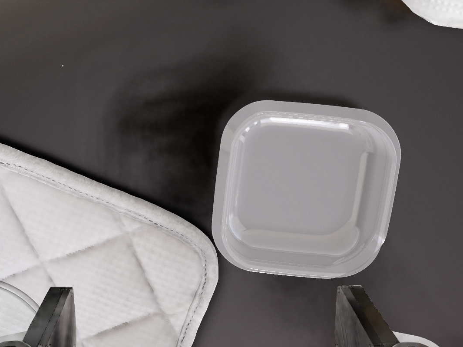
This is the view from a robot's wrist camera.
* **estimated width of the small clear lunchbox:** 9.0 centimetres
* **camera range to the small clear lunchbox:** 33.5 centimetres
